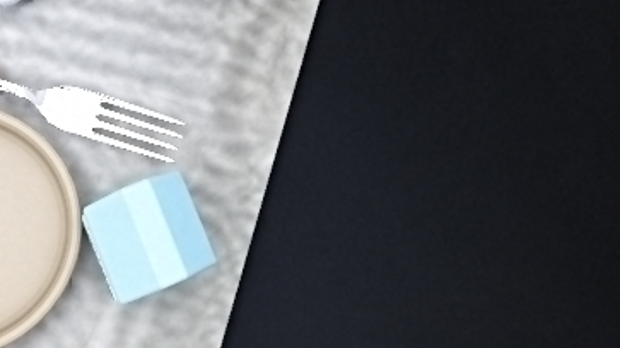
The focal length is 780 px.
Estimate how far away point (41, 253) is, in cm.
39.0
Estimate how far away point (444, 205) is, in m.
0.439
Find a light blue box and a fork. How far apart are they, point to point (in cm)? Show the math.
Light blue box: at (163, 232), depth: about 33.2 cm
Fork: at (81, 104), depth: about 41.0 cm
Gap across the image: about 7.5 cm
Depth gap = 41.0 - 33.2 = 7.8 cm
Total distance = sqrt(gap across the image^2 + depth gap^2) = sqrt(7.5^2 + 7.8^2) = 10.8 cm
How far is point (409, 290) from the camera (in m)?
0.426
